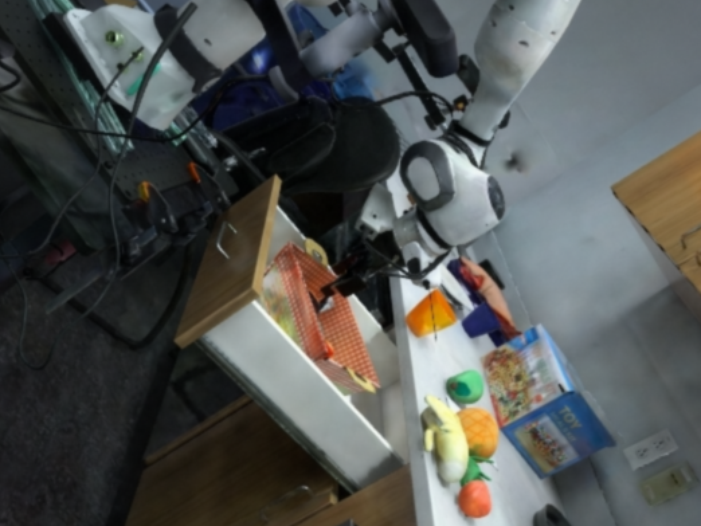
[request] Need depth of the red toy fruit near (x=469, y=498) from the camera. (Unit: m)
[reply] 1.14 metres
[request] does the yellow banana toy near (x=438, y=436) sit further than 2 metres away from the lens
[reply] No
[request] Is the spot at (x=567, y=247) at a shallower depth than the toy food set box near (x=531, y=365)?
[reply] No
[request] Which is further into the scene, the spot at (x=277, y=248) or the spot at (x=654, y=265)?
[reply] The spot at (x=654, y=265)
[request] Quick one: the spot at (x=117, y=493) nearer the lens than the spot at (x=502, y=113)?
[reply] No
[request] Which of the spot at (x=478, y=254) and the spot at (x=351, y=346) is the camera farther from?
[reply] The spot at (x=478, y=254)
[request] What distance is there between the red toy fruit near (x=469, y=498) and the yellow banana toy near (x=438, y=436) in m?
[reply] 0.10 metres
